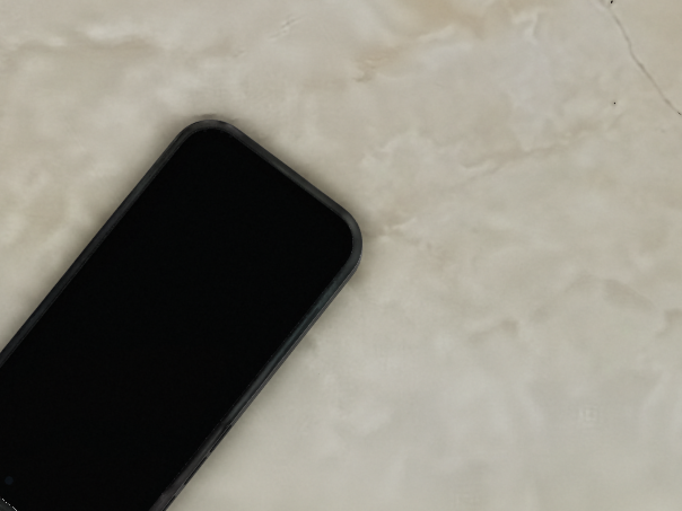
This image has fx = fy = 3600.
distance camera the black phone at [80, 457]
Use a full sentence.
Seen from the camera, the black phone at [80, 457] lies at a depth of 1.20 metres.

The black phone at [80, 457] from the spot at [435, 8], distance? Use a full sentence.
The estimated distance from the spot at [435, 8] to the black phone at [80, 457] is 0.20 metres.

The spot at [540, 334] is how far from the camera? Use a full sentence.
The spot at [540, 334] appears at a camera distance of 1.22 metres.

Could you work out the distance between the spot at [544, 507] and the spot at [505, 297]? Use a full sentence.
The segment joining the spot at [544, 507] and the spot at [505, 297] has a length of 0.07 metres.

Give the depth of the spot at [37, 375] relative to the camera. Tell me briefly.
The spot at [37, 375] sits 1.20 metres from the camera.

